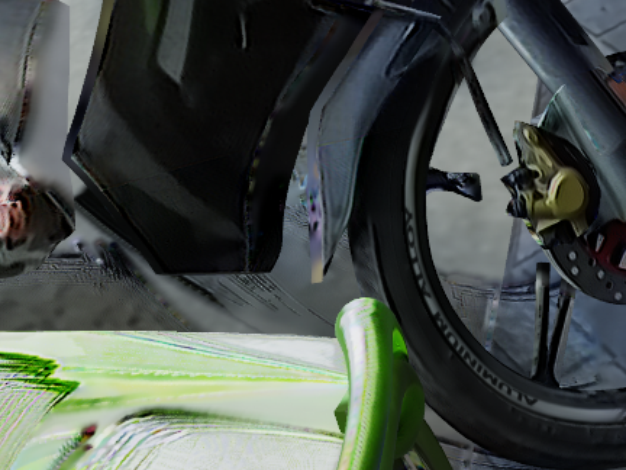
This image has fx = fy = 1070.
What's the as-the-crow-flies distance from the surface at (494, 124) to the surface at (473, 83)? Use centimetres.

approximately 3.9 centimetres

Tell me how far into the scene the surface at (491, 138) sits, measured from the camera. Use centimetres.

approximately 92.5 centimetres

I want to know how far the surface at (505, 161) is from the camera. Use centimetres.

approximately 91.8 centimetres

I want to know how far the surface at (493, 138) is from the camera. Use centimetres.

approximately 92.4 centimetres

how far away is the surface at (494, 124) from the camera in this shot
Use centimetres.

approximately 92.7 centimetres

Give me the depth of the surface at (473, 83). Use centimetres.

approximately 92.9 centimetres

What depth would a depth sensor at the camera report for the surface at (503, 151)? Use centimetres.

approximately 92.0 centimetres

